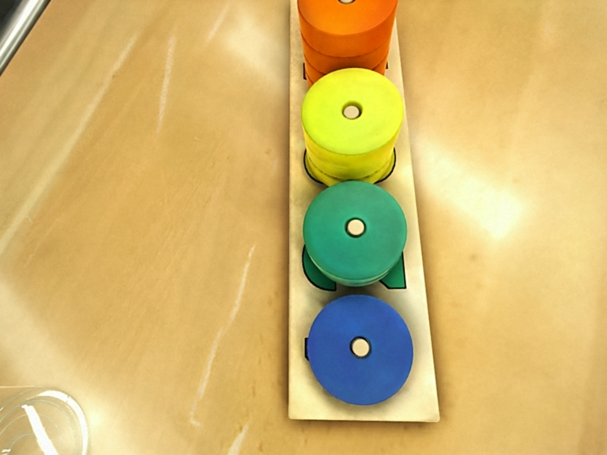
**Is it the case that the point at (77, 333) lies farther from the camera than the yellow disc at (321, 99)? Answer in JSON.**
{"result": true}

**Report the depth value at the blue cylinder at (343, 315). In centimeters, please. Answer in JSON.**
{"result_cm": 12.0}

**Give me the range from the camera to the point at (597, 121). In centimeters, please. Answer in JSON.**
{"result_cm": 15.3}

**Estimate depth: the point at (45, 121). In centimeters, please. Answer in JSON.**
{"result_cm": 18.7}

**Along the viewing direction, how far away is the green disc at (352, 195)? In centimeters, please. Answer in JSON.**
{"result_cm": 12.1}

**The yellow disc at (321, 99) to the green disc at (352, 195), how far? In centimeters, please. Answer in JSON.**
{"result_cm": 3.7}

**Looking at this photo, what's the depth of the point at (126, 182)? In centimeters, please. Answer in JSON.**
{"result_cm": 17.0}

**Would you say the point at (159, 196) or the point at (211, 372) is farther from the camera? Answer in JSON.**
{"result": "point at (159, 196)"}

